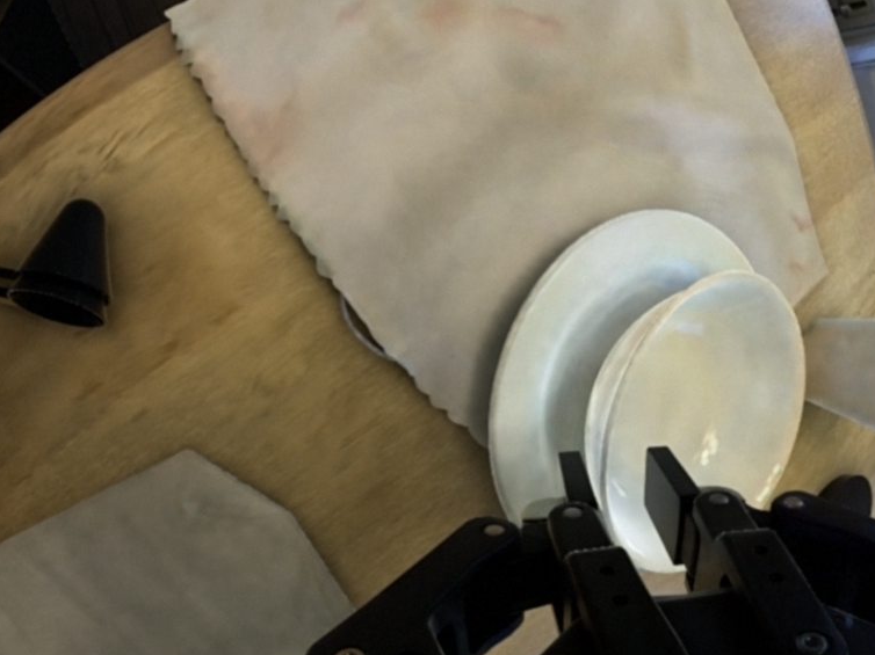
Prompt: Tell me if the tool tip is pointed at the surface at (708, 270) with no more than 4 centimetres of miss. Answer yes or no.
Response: no

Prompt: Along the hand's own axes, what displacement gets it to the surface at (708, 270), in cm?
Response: 6 centimetres to the right, 6 centimetres up, 9 centimetres forward

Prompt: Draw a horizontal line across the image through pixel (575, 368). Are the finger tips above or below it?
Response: below

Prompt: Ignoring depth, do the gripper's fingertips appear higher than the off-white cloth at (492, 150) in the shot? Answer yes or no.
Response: no

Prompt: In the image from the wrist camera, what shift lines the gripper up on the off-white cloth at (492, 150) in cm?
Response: 4 centimetres to the left, 11 centimetres up

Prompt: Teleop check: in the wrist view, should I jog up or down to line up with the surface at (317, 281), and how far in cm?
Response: 6 centimetres up

